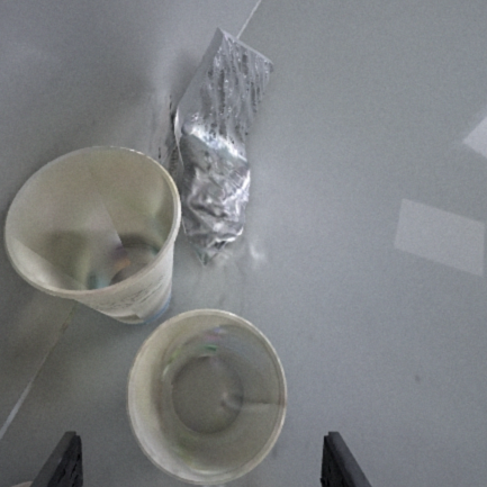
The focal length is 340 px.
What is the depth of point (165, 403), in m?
0.24
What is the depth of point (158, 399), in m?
0.22
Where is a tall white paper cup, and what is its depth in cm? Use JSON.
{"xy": [84, 206], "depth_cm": 22.8}
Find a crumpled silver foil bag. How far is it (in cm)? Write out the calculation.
Pixel: (237, 88)
Edge pixels: (194, 250), (235, 38)
Apparent size = sqrt((235 - 194)^2 + (250 - 38)^2) = 216 px
True size ≈ 19.5 cm
Distance = focal length * true size / apparent size = 340 * 19.5 / 216 = 30.7 cm
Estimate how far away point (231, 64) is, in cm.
29.9
